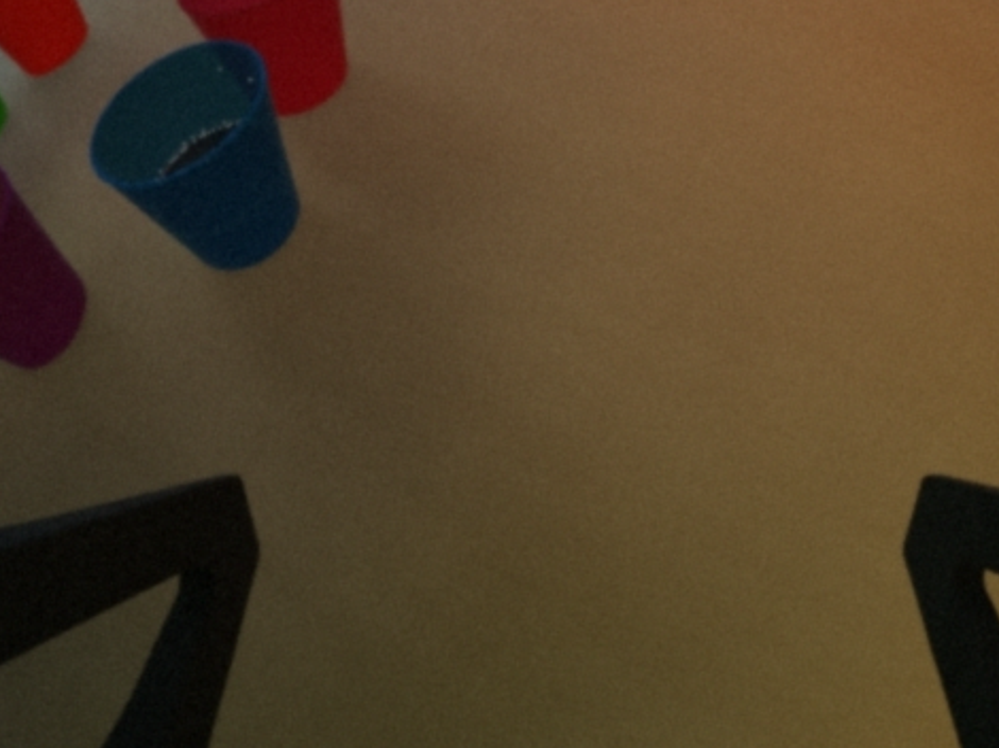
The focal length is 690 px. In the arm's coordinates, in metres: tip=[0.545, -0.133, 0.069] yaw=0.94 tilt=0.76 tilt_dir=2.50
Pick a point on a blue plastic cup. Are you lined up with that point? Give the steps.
Blue plastic cup: at (207, 158)
Going straight down, the gripper lands at: (565, 597)
Offset right in the image: about -0.123 m
Offset up in the image: about 0.135 m
Image right, in the arm's axes = (cos(yaw), sin(yaw)) = (cos(0.94), sin(0.94)) = (0.590, 0.808)
Image up, in the arm's axes = (-sin(yaw), cos(yaw)) = (-0.808, 0.590)
Move = offset right * image right + offset up * image up = -0.123 * (0.590, 0.808) + 0.135 * (-0.808, 0.590) = (-0.182, -0.020) m
New position = tip + move = (0.545, -0.133) + (-0.182, -0.020) = (0.363, -0.153) m
Distance to move = sqrt((-0.182)^2 + (-0.020)^2) = 0.183 m
Lined up (within 0.02 m)? 0.183 >= 0.02, so no
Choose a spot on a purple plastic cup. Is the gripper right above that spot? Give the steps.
Purple plastic cup: at (5, 311)
Going straight down, the gripper lands at: (565, 597)
Offset right in the image: about -0.233 m
Offset up in the image: about 0.100 m
Image right, in the arm's axes = (cos(yaw), sin(yaw)) = (cos(0.94), sin(0.94)) = (0.590, 0.808)
Image up, in the arm's axes = (-sin(yaw), cos(yaw)) = (-0.808, 0.590)
Move = offset right * image right + offset up * image up = -0.233 * (0.590, 0.808) + 0.100 * (-0.808, 0.590) = (-0.218, -0.129) m
New position = tip + move = (0.545, -0.133) + (-0.218, -0.129) = (0.327, -0.262) m
Distance to move = sqrt((-0.218)^2 + (-0.129)^2) = 0.253 m
Lined up (within 0.02 m)? 0.253 >= 0.02, so no
